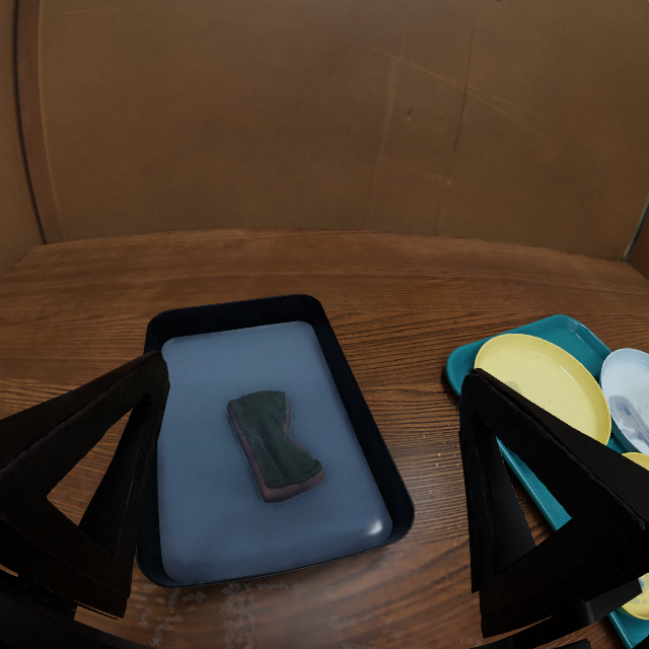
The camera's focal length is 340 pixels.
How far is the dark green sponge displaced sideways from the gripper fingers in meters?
0.035 m left.
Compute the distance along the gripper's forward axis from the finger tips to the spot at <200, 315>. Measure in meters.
About 0.214 m.
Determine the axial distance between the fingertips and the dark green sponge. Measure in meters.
About 0.074 m.
